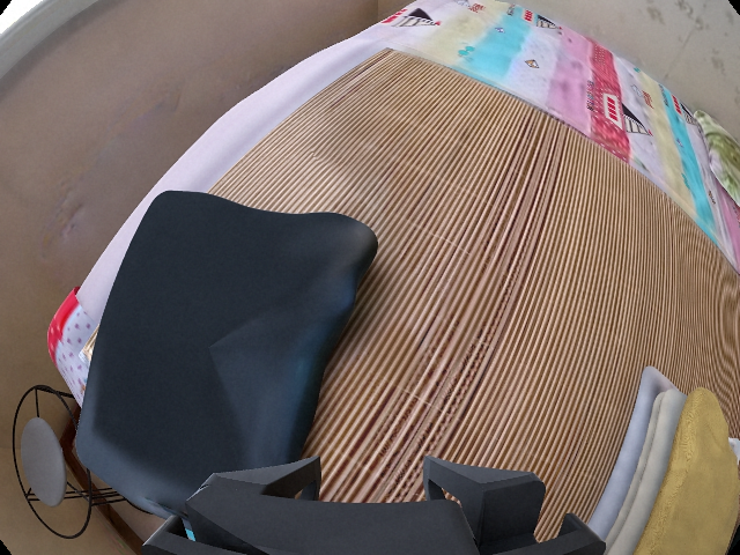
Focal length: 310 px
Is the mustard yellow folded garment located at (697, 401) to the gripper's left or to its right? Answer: Right.
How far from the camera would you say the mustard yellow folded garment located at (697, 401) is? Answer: 7 inches.
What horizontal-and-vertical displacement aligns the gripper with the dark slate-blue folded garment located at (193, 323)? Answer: Left 6 inches, up 2 inches.
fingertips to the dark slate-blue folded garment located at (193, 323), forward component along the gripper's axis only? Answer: 4 inches.
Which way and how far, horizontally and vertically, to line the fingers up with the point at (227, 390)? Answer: Left 4 inches, up 0 inches.
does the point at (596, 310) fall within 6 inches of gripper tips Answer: No.
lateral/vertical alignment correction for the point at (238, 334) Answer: Left 4 inches, up 2 inches.
